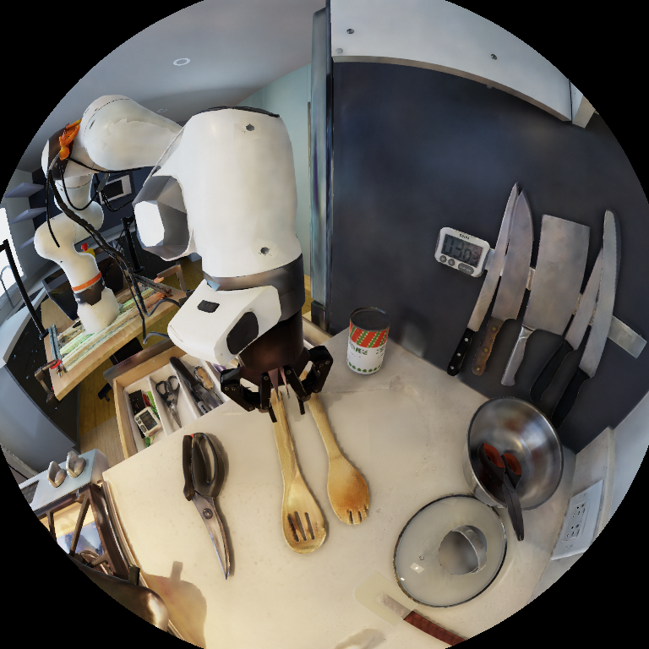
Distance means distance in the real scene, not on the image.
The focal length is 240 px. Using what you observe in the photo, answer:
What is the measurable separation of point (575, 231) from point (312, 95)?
60.0 centimetres

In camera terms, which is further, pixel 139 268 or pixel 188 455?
pixel 139 268

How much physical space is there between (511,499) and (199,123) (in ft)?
1.59

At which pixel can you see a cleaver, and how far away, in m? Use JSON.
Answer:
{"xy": [549, 279], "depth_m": 0.226}

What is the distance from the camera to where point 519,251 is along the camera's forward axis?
0.818ft

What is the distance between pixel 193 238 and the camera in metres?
0.16

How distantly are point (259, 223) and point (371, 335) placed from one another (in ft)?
0.96

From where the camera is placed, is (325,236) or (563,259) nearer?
(563,259)

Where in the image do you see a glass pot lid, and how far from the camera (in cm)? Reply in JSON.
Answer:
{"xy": [463, 539], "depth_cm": 17.6}

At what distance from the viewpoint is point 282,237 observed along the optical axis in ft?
0.55

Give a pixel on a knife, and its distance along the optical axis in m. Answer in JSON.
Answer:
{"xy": [493, 267], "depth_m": 0.292}

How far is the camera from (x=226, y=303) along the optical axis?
6.31 inches

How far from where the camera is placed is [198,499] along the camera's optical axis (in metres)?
0.24

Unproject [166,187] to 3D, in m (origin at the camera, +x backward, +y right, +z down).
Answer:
(-0.133, -0.120, -0.104)

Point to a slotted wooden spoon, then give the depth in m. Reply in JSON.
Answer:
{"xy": [289, 467], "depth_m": 0.303}

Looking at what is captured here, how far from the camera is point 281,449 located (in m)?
0.33

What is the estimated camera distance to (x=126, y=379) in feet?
1.73

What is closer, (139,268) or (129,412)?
(129,412)

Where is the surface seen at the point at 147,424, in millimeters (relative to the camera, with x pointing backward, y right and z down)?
(-465, -463, 262)

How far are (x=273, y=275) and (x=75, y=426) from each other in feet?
6.78

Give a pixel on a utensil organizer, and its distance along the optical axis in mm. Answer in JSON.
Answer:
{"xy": [149, 381], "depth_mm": 557}

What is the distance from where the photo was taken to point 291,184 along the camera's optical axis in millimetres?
152

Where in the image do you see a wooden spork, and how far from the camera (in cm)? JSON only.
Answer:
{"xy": [346, 477], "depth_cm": 29.3}
